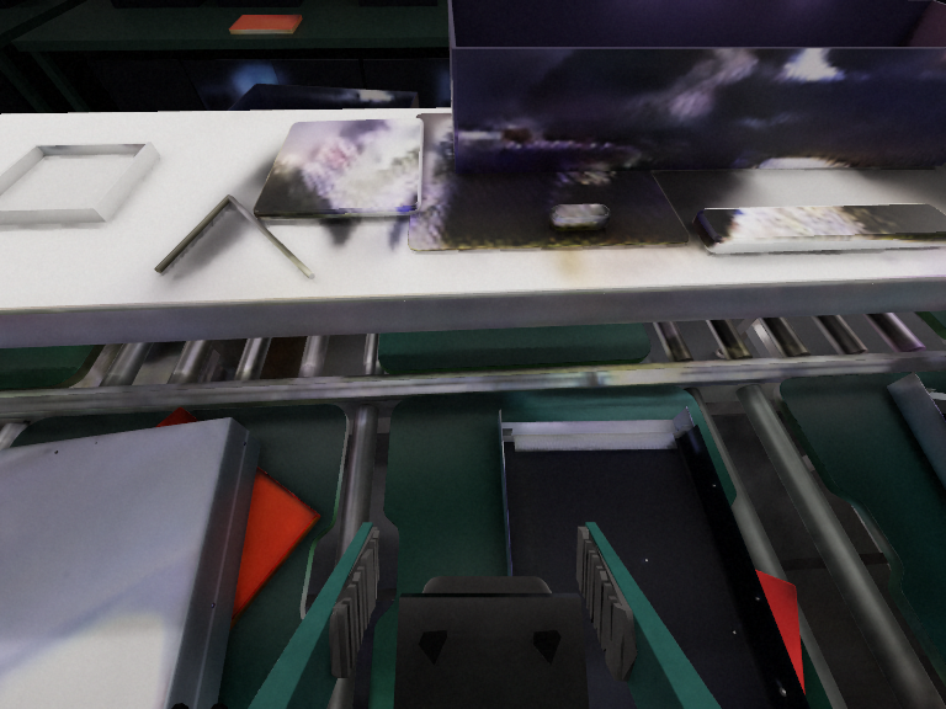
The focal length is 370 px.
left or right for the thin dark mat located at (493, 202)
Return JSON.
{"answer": "right"}

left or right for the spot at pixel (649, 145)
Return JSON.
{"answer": "right"}

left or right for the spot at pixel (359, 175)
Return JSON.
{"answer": "left"}

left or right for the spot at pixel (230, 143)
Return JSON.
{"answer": "left"}

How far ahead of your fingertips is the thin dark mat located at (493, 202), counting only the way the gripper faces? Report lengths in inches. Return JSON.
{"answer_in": 6.9}

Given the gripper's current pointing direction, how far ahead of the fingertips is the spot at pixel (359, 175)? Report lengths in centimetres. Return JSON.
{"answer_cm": 18.5}

